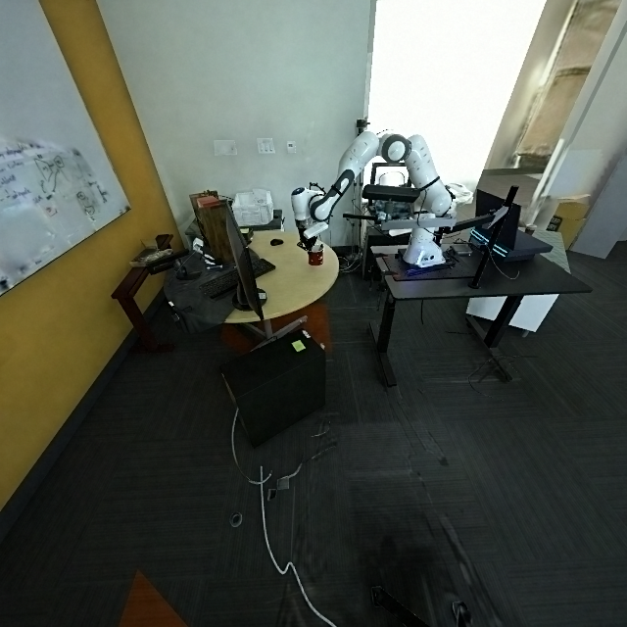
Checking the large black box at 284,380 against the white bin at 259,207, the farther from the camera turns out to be the white bin.
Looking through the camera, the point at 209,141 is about 255 cm away.
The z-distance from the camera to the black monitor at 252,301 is 113 cm.
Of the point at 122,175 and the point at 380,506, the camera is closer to the point at 380,506.
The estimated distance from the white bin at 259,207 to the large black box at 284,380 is 183 cm.
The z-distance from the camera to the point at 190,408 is 173 cm.
